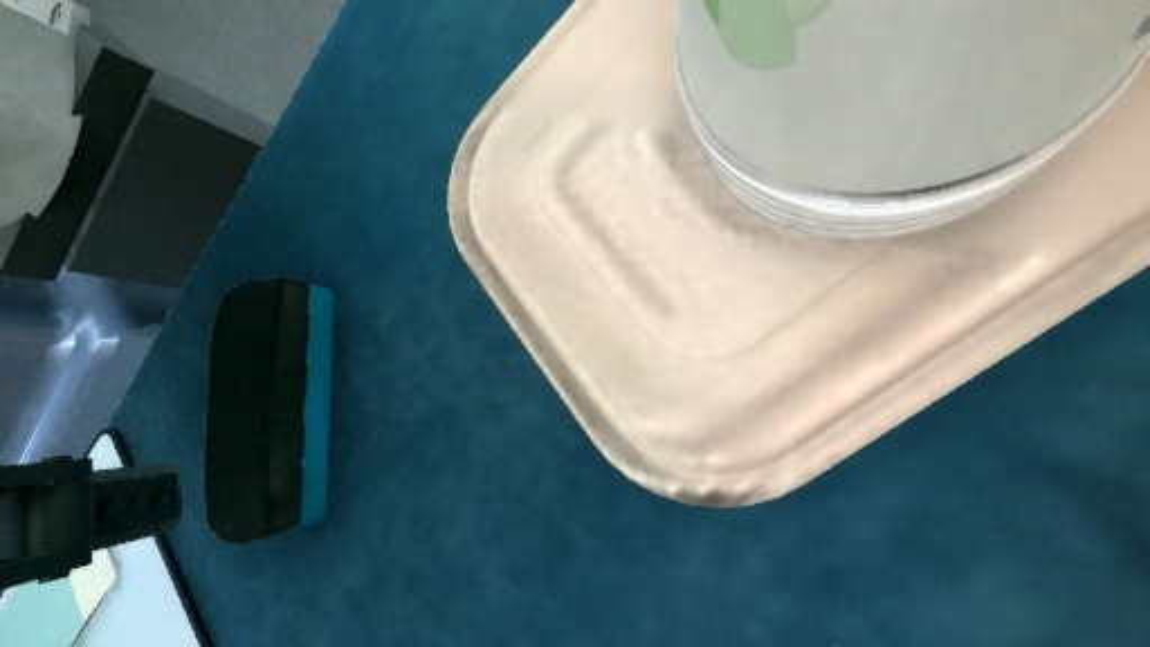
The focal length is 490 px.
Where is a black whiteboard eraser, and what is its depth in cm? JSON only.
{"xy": [268, 342], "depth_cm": 20.5}
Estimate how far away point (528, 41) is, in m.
0.201
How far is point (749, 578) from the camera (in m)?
0.145
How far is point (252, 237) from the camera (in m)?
0.261
